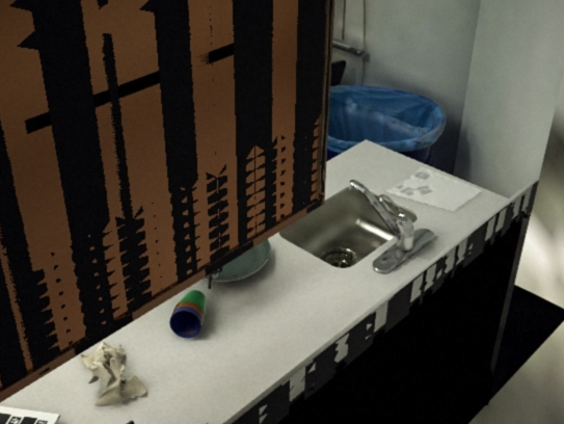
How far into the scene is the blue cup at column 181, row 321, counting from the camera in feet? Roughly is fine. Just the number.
6
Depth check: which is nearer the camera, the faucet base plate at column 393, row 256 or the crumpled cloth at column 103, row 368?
crumpled cloth
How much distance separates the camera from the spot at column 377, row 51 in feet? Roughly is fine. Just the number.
11
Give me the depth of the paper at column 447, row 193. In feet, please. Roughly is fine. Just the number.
8
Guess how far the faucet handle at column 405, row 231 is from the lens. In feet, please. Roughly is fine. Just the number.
7
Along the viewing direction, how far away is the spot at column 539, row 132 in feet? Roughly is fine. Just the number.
7
